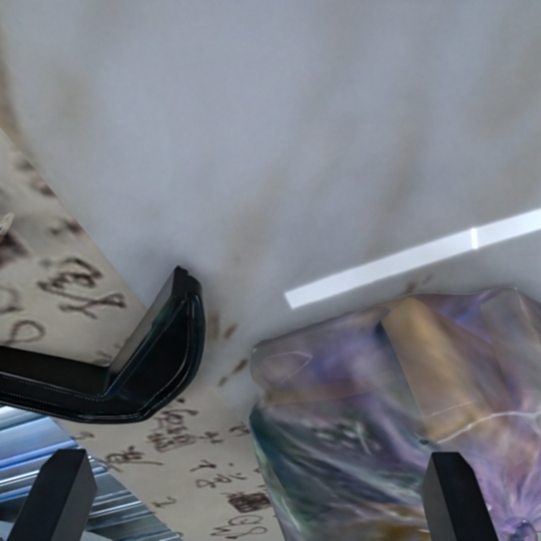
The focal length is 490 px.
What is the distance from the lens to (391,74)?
0.185m

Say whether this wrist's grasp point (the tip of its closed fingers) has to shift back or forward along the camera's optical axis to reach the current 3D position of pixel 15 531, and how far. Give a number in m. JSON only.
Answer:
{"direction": "back", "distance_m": 0.021}

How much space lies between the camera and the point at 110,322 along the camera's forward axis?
0.849ft

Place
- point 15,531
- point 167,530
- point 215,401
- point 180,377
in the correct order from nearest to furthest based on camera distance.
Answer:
1. point 15,531
2. point 180,377
3. point 215,401
4. point 167,530

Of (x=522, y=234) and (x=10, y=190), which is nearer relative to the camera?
(x=10, y=190)

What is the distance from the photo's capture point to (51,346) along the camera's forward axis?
0.265m

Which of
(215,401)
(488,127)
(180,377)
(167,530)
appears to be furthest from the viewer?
(167,530)

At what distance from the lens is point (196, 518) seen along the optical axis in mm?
417

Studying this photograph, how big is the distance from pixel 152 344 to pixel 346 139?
13.1cm

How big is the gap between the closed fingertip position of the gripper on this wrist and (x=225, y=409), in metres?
0.202

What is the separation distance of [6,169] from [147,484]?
0.267m

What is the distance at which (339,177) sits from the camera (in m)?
0.213

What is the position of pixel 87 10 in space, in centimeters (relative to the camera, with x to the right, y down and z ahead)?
(-6.0, -8.6, 16.2)

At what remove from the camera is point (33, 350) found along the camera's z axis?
26.4cm

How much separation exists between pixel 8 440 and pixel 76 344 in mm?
119

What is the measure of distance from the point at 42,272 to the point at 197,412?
0.139 m

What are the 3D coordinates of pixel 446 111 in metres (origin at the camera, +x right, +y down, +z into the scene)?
(0.070, -0.064, 0.196)

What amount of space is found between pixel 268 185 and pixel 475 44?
0.095m

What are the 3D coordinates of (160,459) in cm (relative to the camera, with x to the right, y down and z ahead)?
(-7.9, 13.7, 35.4)

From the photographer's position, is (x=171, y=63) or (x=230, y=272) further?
(x=230, y=272)

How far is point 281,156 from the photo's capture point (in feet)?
0.670

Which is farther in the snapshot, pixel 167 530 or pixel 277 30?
pixel 167 530

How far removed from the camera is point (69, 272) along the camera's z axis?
235mm

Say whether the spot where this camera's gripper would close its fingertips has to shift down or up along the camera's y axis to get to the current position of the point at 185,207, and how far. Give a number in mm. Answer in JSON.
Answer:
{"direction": "up", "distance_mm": 80}

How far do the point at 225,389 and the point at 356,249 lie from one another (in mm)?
127

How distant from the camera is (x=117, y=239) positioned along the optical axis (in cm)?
22.3

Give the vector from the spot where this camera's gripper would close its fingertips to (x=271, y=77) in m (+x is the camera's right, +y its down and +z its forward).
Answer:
(0.002, -0.124, 0.058)
